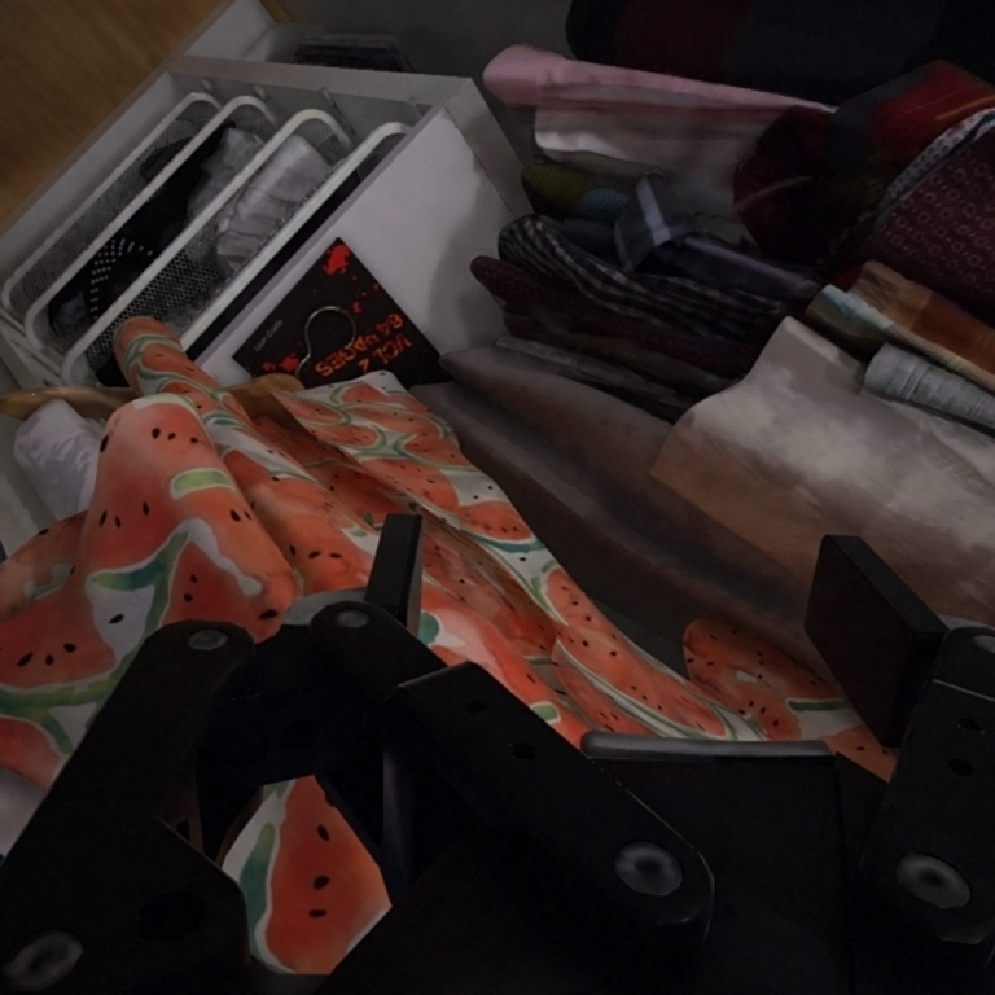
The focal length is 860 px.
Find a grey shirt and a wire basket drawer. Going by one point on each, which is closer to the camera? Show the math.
Grey shirt: at (888, 376), depth ≈ 42.5 cm
Wire basket drawer: at (382, 135), depth ≈ 85.7 cm
Comparison: 42.5 < 85.7
Answer: grey shirt
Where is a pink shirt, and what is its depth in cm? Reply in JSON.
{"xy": [542, 100], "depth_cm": 72.8}
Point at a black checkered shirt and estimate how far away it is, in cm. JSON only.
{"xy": [723, 314], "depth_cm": 58.7}
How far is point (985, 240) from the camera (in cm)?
42.5
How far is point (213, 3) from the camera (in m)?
1.443
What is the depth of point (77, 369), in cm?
100.6
